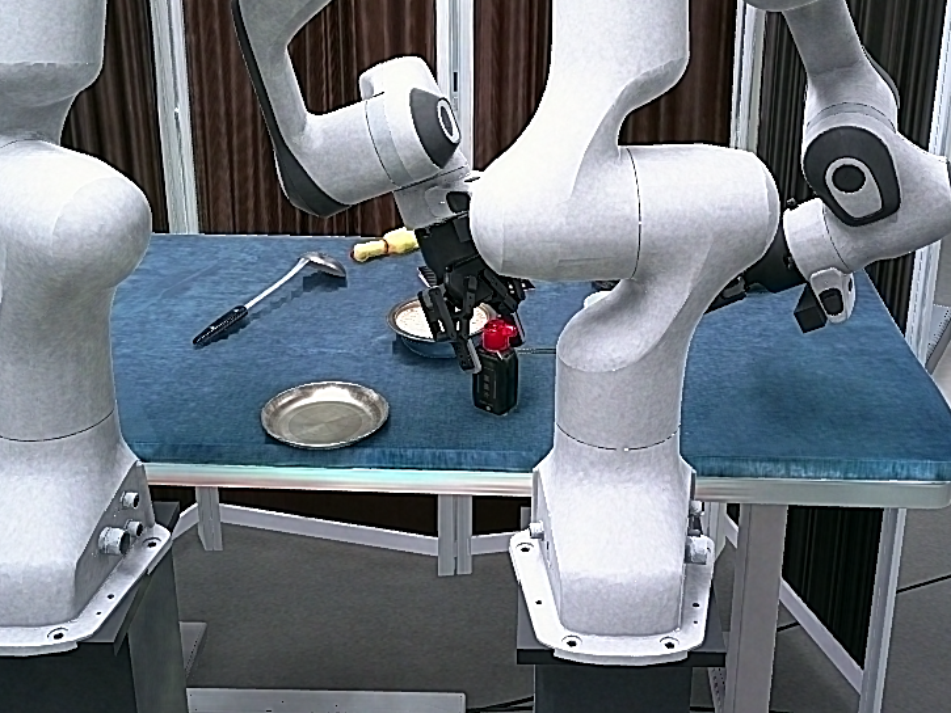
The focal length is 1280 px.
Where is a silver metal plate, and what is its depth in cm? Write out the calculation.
Location: (356, 408)
Endpoints: (261, 415), (388, 415)
Span in pixels = 388 - 261 = 127 px
Real span ~ 13.8 cm
Depth = focal length * real span / span in pixels = 1280 * 13.8 / 127 = 139.1 cm
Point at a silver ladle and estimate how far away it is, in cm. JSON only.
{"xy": [335, 269], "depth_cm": 178.1}
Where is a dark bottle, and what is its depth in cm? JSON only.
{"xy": [501, 366], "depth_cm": 139.8}
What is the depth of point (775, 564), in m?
1.729
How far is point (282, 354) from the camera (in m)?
1.557
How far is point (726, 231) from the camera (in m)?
1.023
